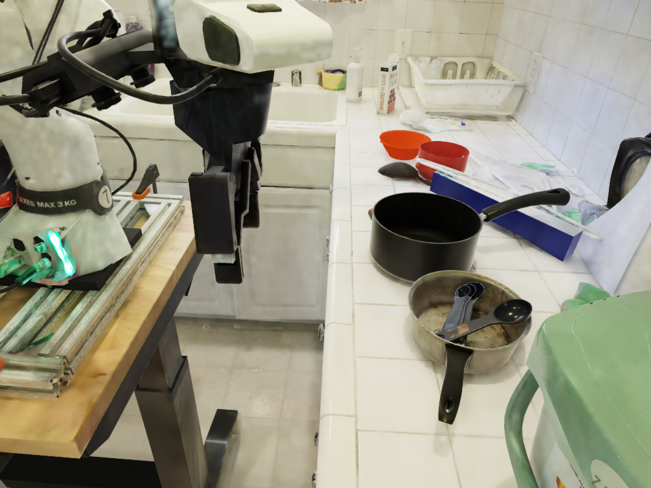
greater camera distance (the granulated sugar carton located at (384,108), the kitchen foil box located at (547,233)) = the granulated sugar carton
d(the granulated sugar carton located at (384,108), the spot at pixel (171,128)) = 725 mm
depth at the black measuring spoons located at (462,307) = 625 mm
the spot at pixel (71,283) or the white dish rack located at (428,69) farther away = the white dish rack located at (428,69)
